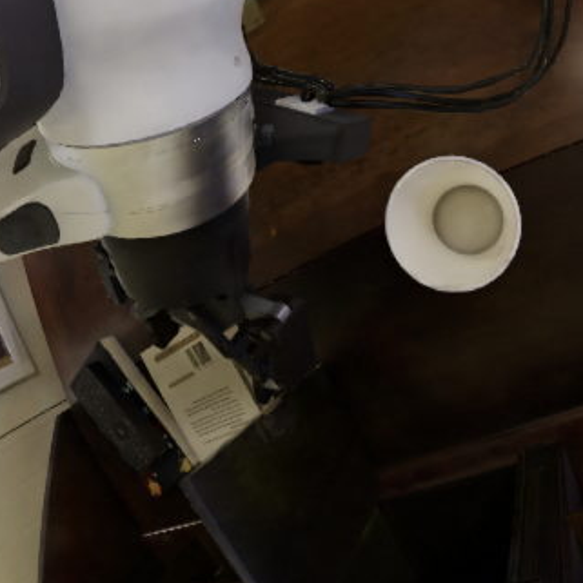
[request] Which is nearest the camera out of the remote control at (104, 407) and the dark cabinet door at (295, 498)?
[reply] The dark cabinet door.
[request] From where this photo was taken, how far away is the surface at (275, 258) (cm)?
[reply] Roughly 49.4 cm.
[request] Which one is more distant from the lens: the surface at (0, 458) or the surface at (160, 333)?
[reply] The surface at (0, 458).
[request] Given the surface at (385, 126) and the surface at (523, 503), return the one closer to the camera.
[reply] The surface at (523, 503).
